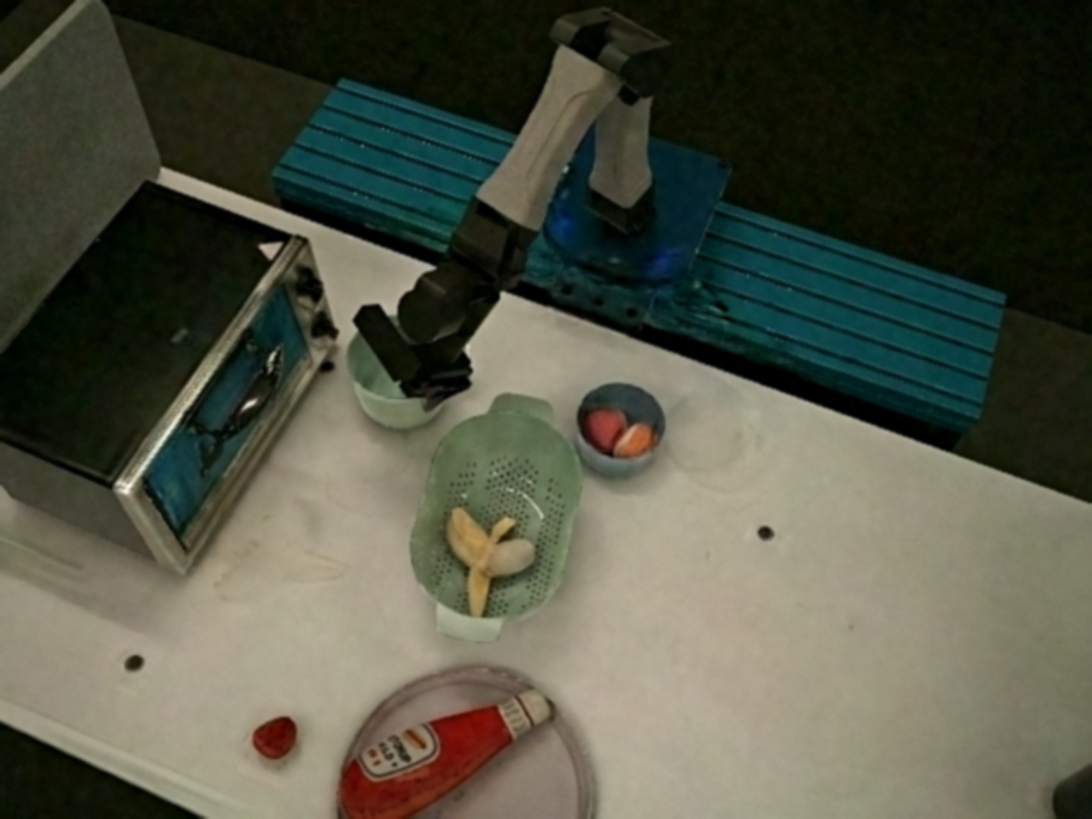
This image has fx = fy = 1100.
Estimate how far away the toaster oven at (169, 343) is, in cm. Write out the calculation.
True size ~ 41.1 cm
Edges: (56, 517), (252, 218)
Size in pixels = sqrt((252 - 56)**2 + (517 - 218)**2) = 358 px
Depth = focal length * true size / size in pixels = 1100 * 41.1 / 358 = 126.3 cm
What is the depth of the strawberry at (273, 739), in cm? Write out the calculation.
True size ~ 4.5 cm
Edges: (256, 748), (296, 728)
Size in pixels = sqrt((296 - 256)**2 + (748 - 728)**2) = 45 px
Depth = focal length * true size / size in pixels = 1100 * 4.5 / 45 = 110.0 cm
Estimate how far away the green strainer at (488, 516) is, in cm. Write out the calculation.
True size ~ 17.9 cm
Edges: (421, 503), (571, 533)
Size in pixels = sqrt((571 - 421)**2 + (533 - 503)**2) = 153 px
Depth = focal length * true size / size in pixels = 1100 * 17.9 / 153 = 128.7 cm
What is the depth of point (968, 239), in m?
2.398
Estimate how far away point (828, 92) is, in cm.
262.2
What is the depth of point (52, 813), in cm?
168.8
